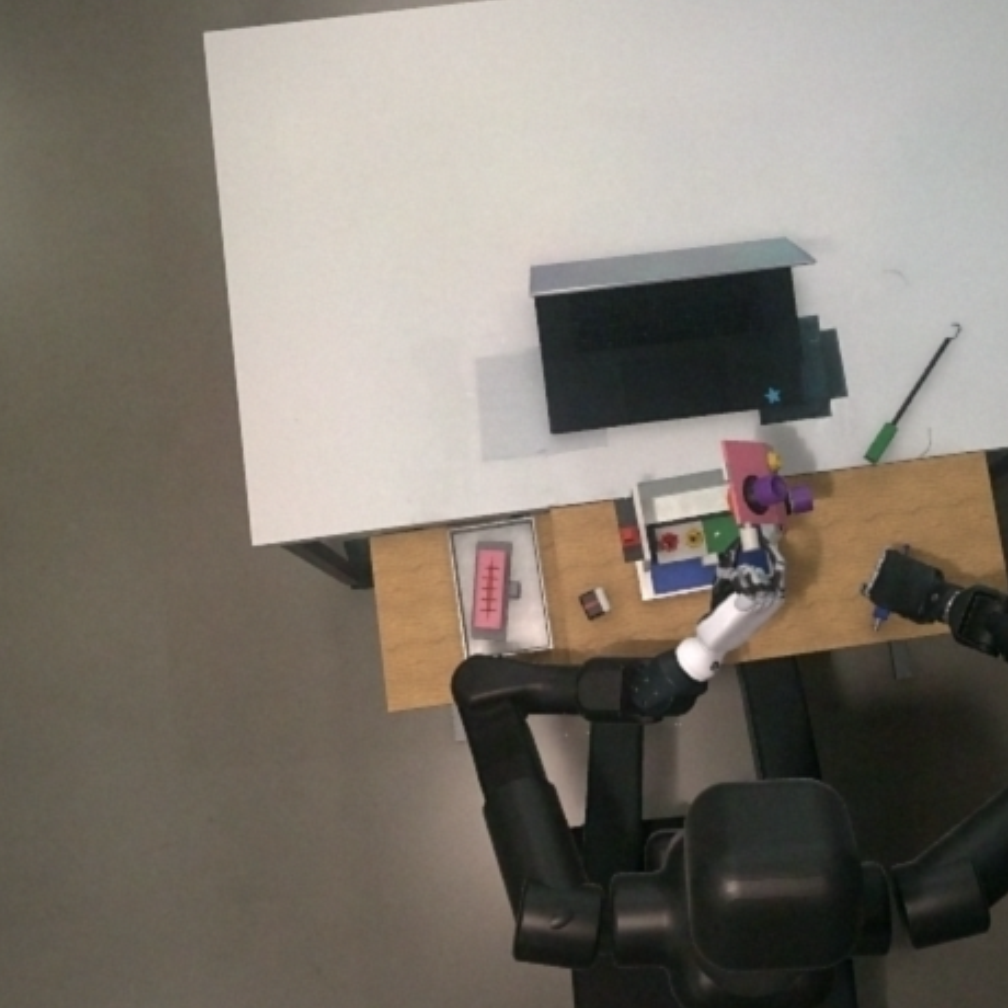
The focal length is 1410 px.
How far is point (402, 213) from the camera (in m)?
2.066
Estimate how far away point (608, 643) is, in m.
1.974
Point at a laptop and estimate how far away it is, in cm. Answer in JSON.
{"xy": [713, 358], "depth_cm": 202.9}
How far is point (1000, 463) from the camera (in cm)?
245.7
